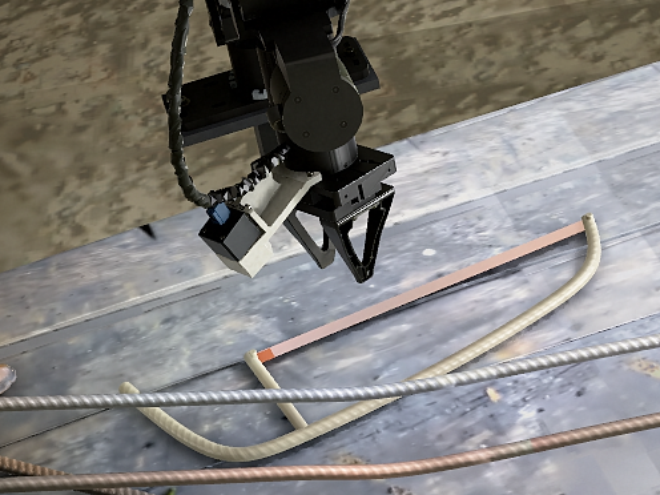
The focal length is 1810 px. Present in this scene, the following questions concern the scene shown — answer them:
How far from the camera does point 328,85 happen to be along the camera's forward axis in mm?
1240

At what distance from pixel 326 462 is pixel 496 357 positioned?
0.172m

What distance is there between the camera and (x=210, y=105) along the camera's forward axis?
1.807 m

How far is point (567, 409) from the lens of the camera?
1437mm

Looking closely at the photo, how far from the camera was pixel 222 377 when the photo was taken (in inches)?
60.29

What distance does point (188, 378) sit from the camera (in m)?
1.538

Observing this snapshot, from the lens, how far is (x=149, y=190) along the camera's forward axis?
8.599 ft

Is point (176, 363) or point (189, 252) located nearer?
point (176, 363)

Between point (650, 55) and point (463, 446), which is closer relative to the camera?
point (463, 446)

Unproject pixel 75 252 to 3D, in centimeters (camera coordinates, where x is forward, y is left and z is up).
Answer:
(169.5, 23.8, -0.4)

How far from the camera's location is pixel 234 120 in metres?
1.798

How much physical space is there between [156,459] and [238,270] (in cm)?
21.4

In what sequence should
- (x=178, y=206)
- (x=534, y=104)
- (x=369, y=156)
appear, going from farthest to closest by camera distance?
(x=178, y=206)
(x=534, y=104)
(x=369, y=156)

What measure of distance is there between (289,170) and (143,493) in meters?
0.285

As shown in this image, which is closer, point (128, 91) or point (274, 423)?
point (274, 423)

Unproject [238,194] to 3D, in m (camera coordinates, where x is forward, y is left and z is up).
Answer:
(1.313, 0.066, 0.038)

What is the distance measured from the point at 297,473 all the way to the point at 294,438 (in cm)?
17.0

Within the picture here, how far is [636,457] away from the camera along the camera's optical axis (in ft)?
4.546

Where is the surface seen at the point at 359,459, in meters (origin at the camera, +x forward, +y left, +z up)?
(1.434, -0.024, -0.168)

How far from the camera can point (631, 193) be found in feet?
5.326

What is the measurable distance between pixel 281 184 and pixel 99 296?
351 mm

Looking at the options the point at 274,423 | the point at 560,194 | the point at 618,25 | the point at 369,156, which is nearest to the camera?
the point at 369,156

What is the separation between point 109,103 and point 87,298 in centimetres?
120.9
